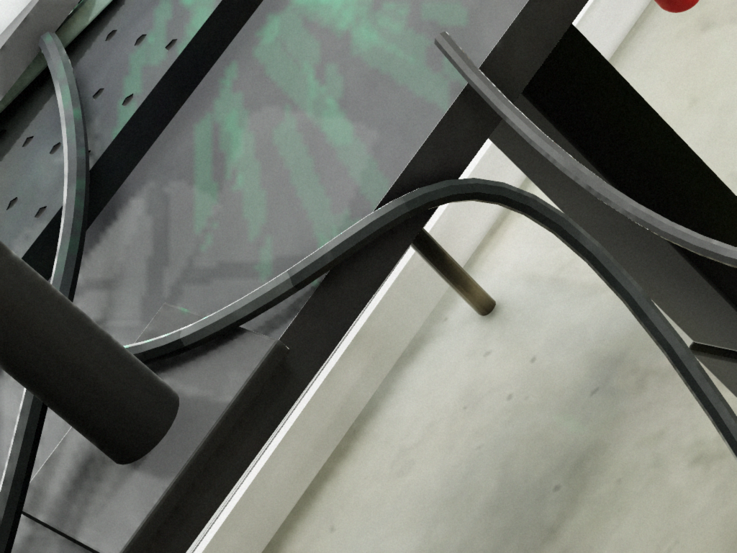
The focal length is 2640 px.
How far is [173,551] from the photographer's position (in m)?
0.768

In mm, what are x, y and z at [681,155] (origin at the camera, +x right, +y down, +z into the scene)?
(140, -54, 1184)

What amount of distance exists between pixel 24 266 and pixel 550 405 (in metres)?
1.396

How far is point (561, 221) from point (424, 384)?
58.41 inches

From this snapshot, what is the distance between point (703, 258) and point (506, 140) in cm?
10.4

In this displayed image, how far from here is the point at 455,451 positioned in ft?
7.134

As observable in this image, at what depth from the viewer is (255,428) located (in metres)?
0.776

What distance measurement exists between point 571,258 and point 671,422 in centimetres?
28.2

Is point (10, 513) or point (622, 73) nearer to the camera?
point (10, 513)

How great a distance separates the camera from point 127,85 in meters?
0.940

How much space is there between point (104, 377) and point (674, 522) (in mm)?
1202

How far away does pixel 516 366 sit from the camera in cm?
219.5

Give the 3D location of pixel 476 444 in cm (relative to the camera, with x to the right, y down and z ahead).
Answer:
(8.8, 13.8, 216.0)

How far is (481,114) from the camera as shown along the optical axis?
80.1 centimetres

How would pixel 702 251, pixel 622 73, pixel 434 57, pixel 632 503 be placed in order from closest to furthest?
pixel 702 251
pixel 434 57
pixel 632 503
pixel 622 73

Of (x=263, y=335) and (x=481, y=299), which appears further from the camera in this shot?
(x=481, y=299)

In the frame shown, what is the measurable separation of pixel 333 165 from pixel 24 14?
19.7cm

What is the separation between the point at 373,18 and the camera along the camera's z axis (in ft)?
2.855

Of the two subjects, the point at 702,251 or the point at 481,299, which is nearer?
the point at 702,251

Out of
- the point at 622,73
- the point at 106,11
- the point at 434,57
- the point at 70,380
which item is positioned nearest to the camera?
the point at 70,380

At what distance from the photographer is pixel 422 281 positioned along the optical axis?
2.331m

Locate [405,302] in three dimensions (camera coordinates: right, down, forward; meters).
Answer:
(0.033, 0.023, 2.324)

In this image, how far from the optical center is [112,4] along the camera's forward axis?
0.998 metres
